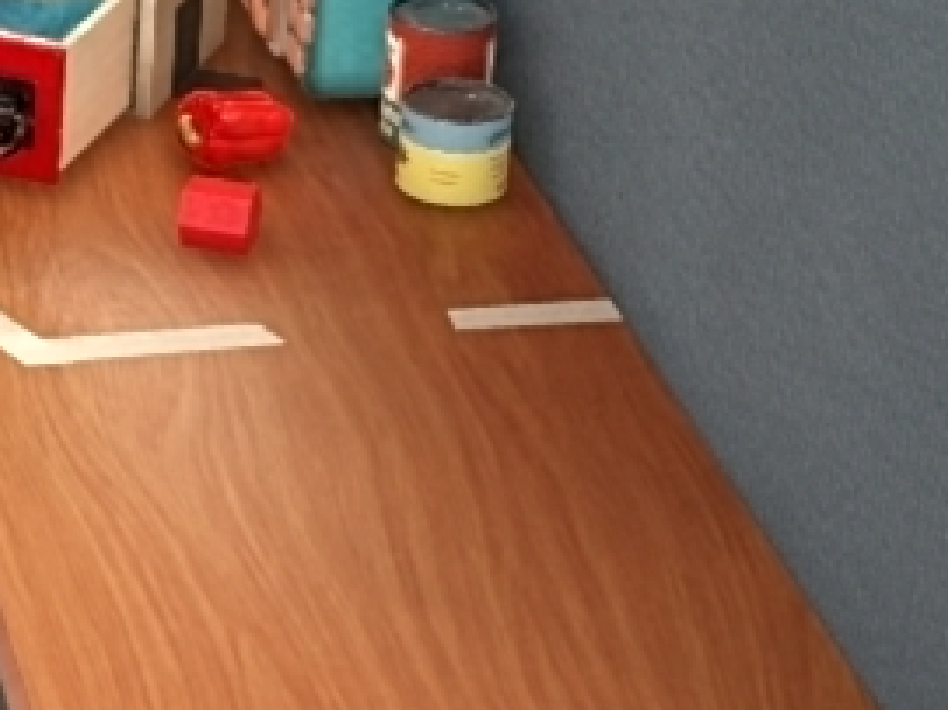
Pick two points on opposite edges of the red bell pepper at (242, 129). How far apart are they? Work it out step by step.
Real size ≈ 7.1 cm
Endpoints: (175, 129), (289, 129)
Size in the image = 289 - 175 = 114 px
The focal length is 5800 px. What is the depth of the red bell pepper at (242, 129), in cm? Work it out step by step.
Distance from the camera = focal length × real size / size in the image = 5800 × 7.1 / 114 = 361.2 cm
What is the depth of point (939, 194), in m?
2.792
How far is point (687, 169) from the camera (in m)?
3.185
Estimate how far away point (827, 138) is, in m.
2.951
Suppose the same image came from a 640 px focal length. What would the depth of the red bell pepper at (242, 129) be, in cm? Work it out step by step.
Distance from the camera = focal length × real size / size in the image = 640 × 7.1 / 114 = 39.9 cm
